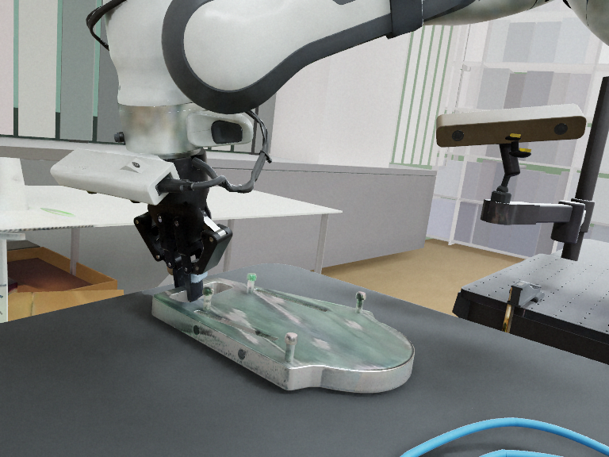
less depth (the blue cable located at 461,432 vs the flat plate located at 367,362): the blue cable
pixel 509,412 camera range: 416 millimeters
pixel 101,12 depth from viewpoint: 421 millimeters
